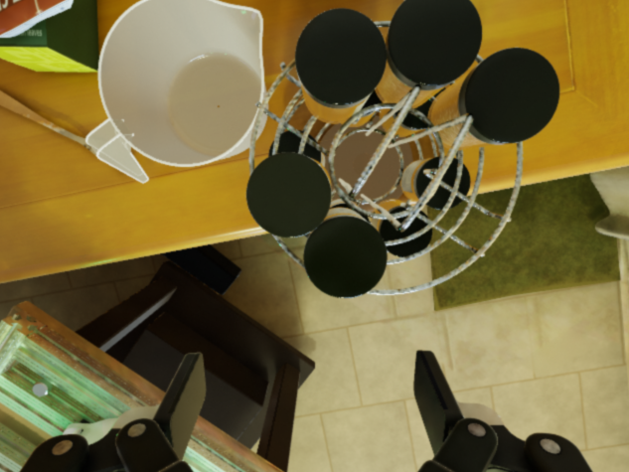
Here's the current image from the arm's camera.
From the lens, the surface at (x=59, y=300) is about 138.9 centimetres away.
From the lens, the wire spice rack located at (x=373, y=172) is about 42.4 centimetres away.
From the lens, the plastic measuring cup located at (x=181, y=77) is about 42.2 centimetres away.
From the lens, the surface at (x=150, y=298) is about 109.7 centimetres away.
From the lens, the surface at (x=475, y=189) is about 28.7 centimetres away.
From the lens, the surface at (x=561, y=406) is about 140.0 centimetres away.
